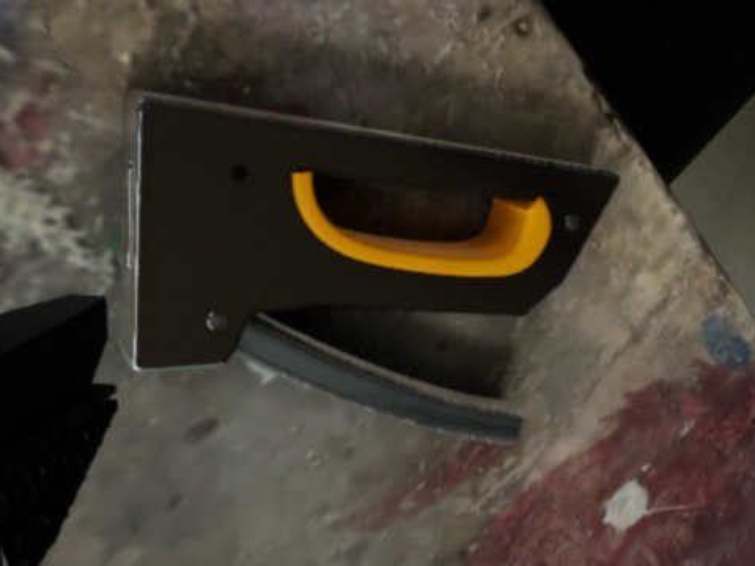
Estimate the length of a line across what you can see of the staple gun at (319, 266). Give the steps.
Real span ≈ 14.4 cm
Edges: (118, 232), (539, 304)
Apparent span = sqrt((539 - 118)^2 + (304 - 232)^2) = 427 px
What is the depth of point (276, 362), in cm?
26.9
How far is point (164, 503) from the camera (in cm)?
28.5
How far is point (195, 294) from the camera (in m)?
0.248
